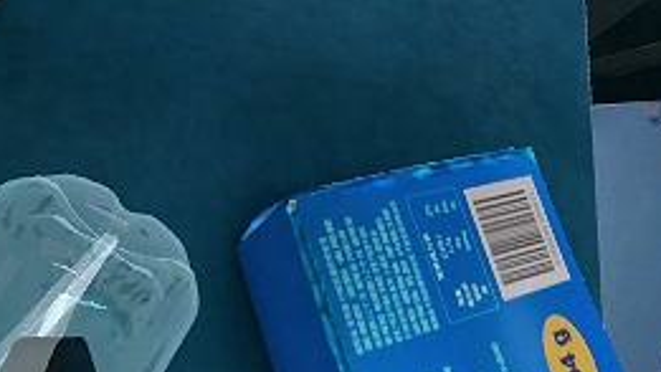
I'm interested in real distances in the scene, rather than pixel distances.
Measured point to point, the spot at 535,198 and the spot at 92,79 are 15.0 cm apart.
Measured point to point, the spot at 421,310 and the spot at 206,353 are 6.9 cm apart.
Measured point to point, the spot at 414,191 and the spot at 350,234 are 2.8 cm apart.
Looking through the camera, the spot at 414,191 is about 25.0 cm away.
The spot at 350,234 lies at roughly 23.6 cm from the camera.
